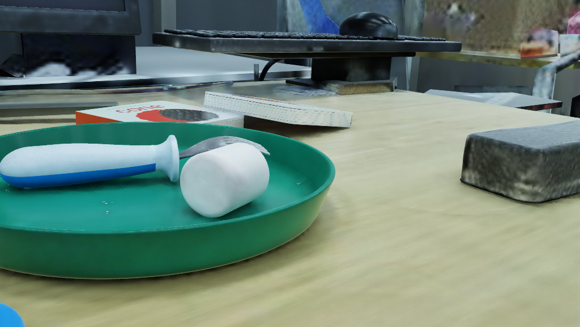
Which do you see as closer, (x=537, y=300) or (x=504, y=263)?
(x=537, y=300)

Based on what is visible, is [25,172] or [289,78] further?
[289,78]

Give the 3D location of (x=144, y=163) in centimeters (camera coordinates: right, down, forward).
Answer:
(-7.3, 0.0, 27.0)

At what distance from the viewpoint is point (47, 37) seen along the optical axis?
964 millimetres

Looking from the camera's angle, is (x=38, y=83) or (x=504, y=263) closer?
(x=504, y=263)

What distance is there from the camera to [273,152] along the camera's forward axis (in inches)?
12.61

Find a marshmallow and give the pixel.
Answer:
[237,169]

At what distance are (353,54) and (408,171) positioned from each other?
372mm

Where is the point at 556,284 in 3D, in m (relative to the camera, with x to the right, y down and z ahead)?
(0.098, 0.044, 0.197)

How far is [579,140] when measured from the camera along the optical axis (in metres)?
0.306

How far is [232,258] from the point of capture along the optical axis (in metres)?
0.196

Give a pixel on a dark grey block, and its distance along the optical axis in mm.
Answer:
[533, 178], 282 mm

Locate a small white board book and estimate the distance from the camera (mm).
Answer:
[301, 117], 409 mm

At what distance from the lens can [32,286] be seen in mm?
179

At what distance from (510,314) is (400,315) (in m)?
0.037

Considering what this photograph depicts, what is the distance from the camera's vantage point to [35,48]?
37.70 inches

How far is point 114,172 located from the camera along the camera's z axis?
0.872 ft

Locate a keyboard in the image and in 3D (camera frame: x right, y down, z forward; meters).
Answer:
(340, 43), at (0.060, -0.143, 0.642)

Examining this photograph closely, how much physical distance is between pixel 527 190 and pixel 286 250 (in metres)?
0.146

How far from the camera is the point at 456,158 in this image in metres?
0.380

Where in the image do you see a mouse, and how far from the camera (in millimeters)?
(357, 26), 711 millimeters

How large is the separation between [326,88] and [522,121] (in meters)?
0.249
